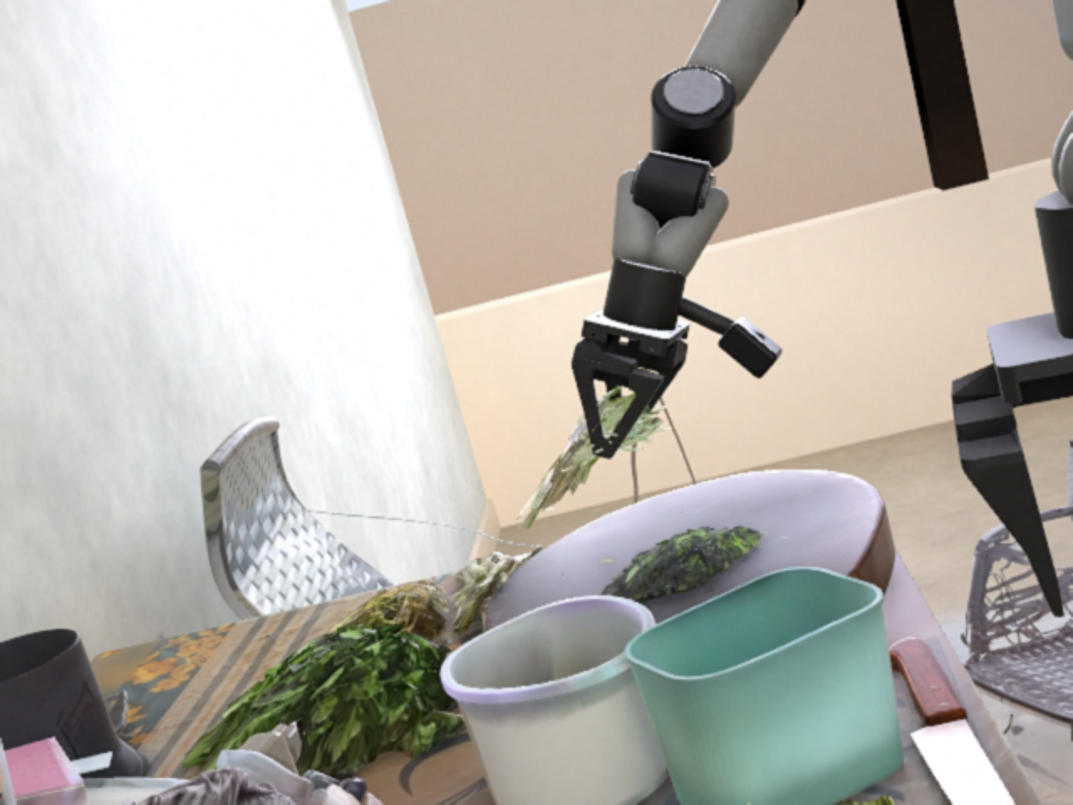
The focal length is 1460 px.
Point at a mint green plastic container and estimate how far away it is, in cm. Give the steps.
Position in the image: (758, 691)
Edges: (658, 741), (890, 655)
Size in pixels = sqrt((890 - 658)^2 + (741 - 655)^2) = 247 px
Real size: about 15.3 cm
Distance = focal length * real size / size in pixels = 1460 * 15.3 / 247 = 90.4 cm
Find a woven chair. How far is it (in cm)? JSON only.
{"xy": [1033, 691], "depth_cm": 218.9}
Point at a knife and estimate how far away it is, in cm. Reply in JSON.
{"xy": [941, 745], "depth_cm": 92.4}
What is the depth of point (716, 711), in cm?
86.0
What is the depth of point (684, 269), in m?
1.089
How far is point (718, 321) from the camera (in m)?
1.093
